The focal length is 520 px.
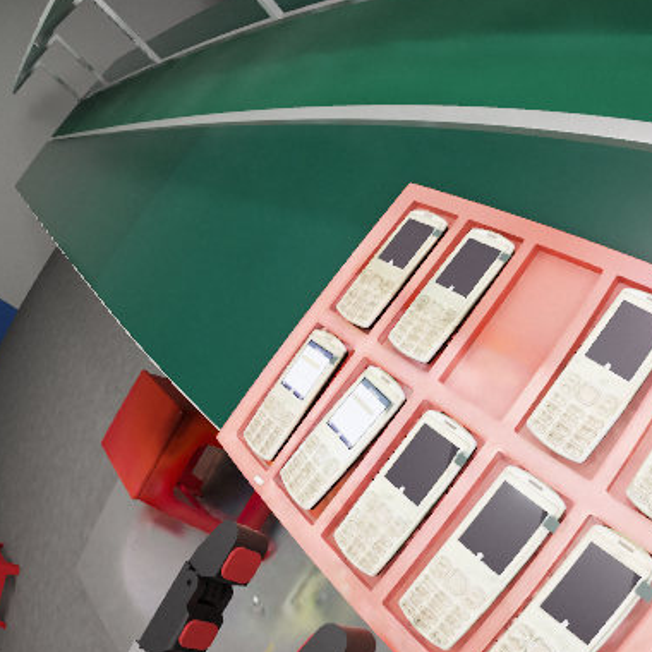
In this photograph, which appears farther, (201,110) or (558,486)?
(201,110)

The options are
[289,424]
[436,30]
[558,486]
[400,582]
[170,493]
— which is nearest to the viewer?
[558,486]

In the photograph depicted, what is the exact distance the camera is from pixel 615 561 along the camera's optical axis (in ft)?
0.849

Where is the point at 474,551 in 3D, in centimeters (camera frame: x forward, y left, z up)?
(32.0, -9.6, -15.3)

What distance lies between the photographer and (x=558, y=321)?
1.241 ft

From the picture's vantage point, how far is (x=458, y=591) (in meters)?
0.311

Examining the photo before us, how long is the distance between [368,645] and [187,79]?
5.690ft

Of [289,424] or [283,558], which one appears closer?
[289,424]

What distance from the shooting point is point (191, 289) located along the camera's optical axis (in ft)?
2.573

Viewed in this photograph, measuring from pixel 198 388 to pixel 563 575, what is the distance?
0.487 metres

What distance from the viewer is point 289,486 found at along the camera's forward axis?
0.447 metres

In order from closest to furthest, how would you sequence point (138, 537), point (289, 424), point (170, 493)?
point (289, 424) < point (170, 493) < point (138, 537)

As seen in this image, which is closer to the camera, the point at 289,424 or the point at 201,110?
the point at 289,424

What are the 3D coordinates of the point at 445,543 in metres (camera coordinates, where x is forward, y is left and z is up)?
(0.338, -0.079, -0.152)

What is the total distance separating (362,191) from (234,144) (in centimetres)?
45.4

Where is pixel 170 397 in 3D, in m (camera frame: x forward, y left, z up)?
(1.287, 0.396, -0.177)

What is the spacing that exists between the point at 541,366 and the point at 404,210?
24.7cm

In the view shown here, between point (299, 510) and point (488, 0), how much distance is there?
2.695 feet

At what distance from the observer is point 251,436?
1.661 ft

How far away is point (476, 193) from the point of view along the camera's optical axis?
1.701 ft

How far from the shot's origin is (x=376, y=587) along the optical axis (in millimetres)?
353

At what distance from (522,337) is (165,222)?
795 mm

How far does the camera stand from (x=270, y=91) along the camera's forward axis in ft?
3.424
